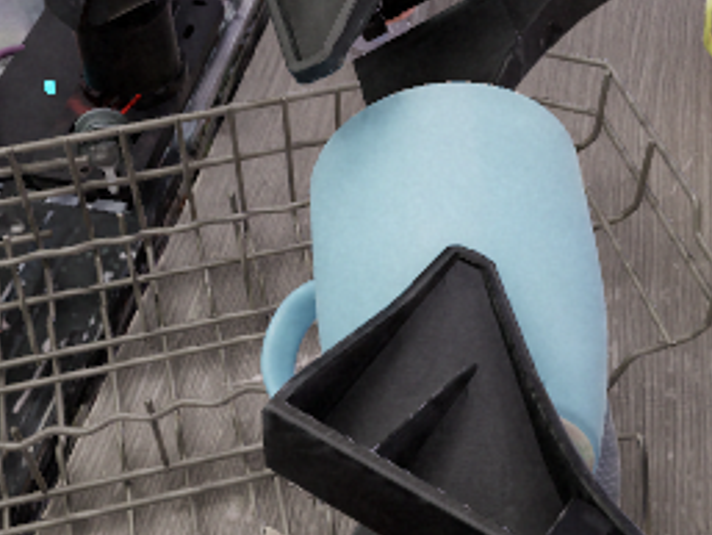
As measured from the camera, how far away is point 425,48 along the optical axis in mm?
374

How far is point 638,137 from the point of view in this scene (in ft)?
2.379

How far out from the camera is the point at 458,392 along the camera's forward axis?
0.245m

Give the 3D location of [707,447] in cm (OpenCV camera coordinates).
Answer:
(17.5, 9.0, 56.8)

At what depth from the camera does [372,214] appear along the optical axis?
298 millimetres

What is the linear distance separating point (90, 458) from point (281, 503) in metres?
0.102

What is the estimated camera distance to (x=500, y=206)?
0.290 metres

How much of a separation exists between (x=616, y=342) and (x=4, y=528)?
32.7 centimetres

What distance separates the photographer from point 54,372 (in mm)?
596

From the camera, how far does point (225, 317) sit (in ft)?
2.005

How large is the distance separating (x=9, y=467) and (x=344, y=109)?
12.63 inches

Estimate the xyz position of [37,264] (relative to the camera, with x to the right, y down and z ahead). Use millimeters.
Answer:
(-186, -2, 657)

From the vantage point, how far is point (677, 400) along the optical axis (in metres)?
0.587

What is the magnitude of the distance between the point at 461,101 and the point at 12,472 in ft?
1.152

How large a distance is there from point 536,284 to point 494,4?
129mm

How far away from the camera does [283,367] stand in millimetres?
367

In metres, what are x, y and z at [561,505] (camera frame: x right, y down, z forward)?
(0.041, 0.048, 0.229)
